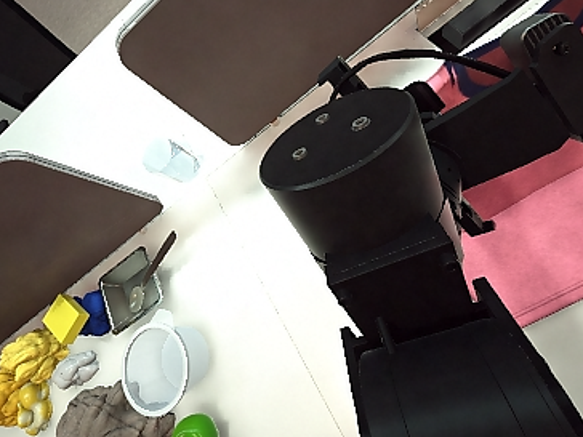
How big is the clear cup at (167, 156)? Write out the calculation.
Actual span ≈ 11.6 cm
Endpoints: (145, 149), (199, 167)
Span in pixels = sqrt((199 - 145)^2 + (167 - 149)^2) = 57 px
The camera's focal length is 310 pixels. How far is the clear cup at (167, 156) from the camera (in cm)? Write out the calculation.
Distance from the camera = focal length * actual span / span in pixels = 310 * 11.6 / 57 = 63.1 cm
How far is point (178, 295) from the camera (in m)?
0.665
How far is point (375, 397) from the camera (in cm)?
9.7
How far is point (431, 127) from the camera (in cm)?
17.8
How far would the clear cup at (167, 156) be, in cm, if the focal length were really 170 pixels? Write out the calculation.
Distance from the camera = focal length * actual span / span in pixels = 170 * 11.6 / 57 = 34.6 cm
